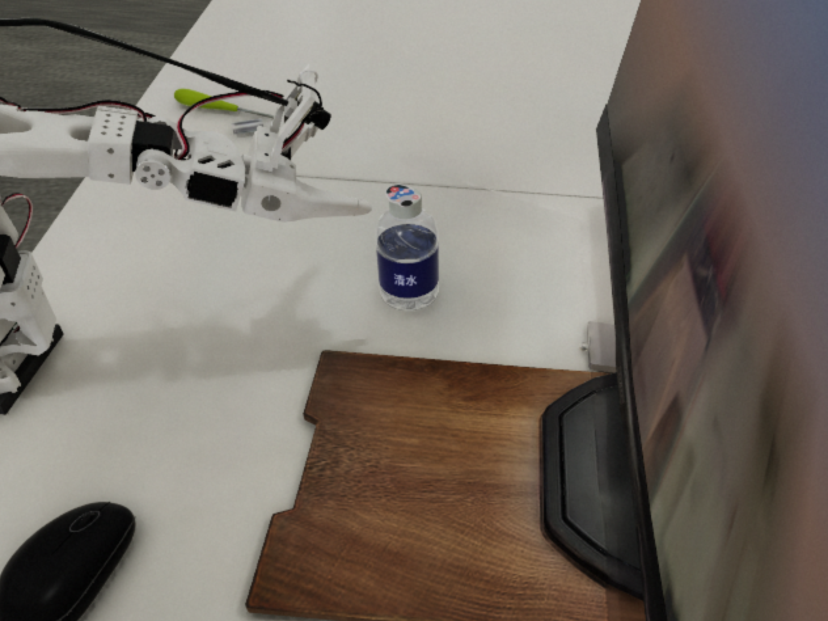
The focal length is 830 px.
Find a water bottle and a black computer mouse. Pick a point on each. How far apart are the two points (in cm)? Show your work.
Water bottle: at (417, 273), depth ≈ 77.7 cm
Black computer mouse: at (56, 575), depth ≈ 58.0 cm
Offset in the image plane ≈ 32.9 cm
Depth offset = 77.7 − 58.0 = 19.7 cm
Distance = √(offset in the image plane² + depth offset²) = √(32.9² + 19.7²) = 38.3 cm
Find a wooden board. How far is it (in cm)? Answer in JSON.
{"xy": [444, 456], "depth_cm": 68.3}
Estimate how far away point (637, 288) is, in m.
0.62
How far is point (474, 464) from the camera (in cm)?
67.8
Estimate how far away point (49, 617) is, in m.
0.56
